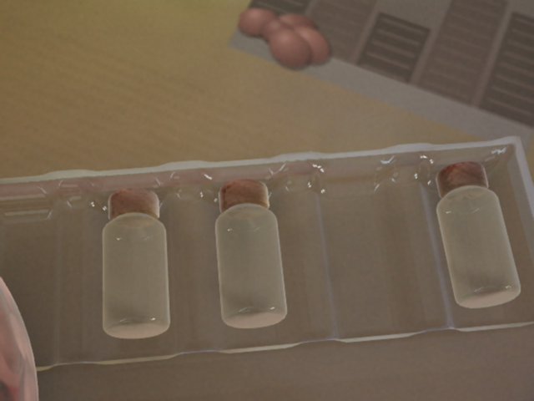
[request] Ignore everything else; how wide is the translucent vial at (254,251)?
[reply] About 0.7 inches
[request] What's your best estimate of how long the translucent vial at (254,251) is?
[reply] About 1.7 inches
